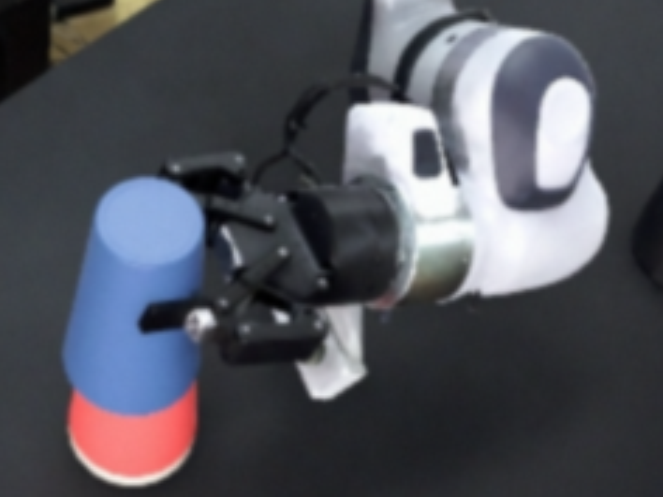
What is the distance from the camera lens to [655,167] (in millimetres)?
1047

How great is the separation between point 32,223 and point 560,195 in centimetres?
39.8

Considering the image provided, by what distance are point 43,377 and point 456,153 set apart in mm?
328

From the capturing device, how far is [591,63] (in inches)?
43.57

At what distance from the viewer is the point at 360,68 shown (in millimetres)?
834

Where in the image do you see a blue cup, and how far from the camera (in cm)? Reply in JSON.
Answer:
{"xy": [141, 369], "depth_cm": 68.7}

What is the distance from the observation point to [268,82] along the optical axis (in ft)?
3.366

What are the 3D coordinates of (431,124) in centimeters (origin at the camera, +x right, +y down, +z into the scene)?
(6.0, -7.6, 73.1)

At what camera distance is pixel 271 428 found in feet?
2.760

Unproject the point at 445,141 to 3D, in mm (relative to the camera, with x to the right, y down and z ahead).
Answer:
(73, -70, 782)

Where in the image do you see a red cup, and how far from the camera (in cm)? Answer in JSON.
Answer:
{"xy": [122, 453], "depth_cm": 76.2}

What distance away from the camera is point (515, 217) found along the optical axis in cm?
77.0

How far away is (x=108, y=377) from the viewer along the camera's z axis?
69.6 centimetres

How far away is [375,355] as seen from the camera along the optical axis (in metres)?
0.891
